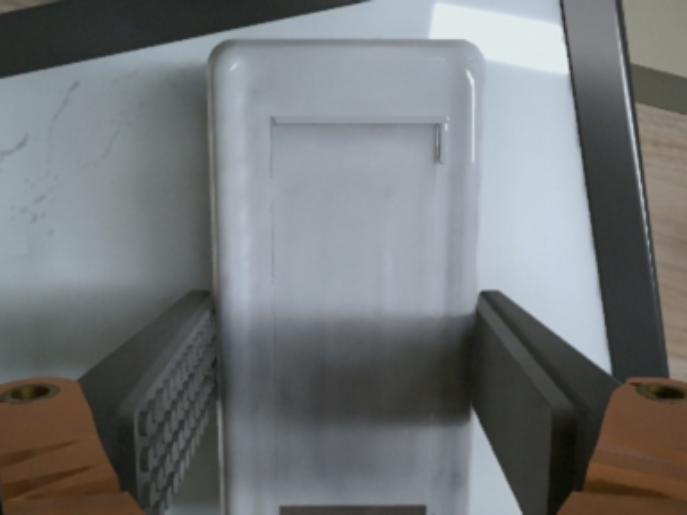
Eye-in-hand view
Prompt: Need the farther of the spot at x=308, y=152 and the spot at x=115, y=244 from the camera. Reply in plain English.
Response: Comparing how far the spot at x=308, y=152 and the spot at x=115, y=244 are from the camera, the farther is the spot at x=115, y=244.

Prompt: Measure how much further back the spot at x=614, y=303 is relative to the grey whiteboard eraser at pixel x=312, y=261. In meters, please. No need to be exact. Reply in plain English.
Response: The spot at x=614, y=303 sits deeper in the scene than the grey whiteboard eraser at pixel x=312, y=261, by 0.05 m.

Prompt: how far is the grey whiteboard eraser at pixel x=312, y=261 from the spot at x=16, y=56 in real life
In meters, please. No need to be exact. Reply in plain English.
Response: Going straight from the spot at x=16, y=56 to the grey whiteboard eraser at pixel x=312, y=261 covers 0.09 m.

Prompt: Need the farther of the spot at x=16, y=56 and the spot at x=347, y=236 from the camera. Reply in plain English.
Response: When the spot at x=16, y=56 and the spot at x=347, y=236 are compared by camera distance, the farther is the spot at x=16, y=56.

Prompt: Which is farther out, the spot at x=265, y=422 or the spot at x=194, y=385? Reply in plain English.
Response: Of the spot at x=265, y=422 and the spot at x=194, y=385, the one farther from the camera is the spot at x=265, y=422.

